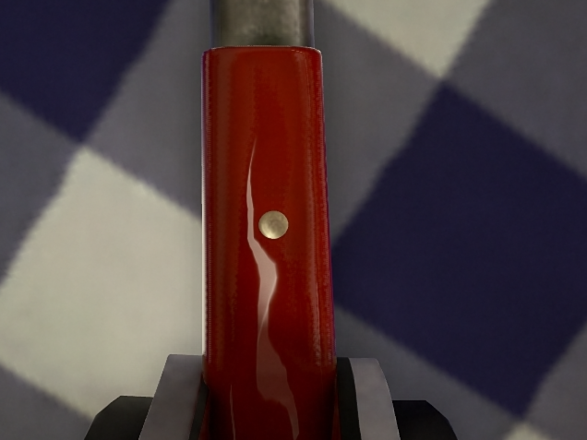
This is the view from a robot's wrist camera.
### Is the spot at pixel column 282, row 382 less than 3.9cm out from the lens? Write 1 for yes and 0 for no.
0

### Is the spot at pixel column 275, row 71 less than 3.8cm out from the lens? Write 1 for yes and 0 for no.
0

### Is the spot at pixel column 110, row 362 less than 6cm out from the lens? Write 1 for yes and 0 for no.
0

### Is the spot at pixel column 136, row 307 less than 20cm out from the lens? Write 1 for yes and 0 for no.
1

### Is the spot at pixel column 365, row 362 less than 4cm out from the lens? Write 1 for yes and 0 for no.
0

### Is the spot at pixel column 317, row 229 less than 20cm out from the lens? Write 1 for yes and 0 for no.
1

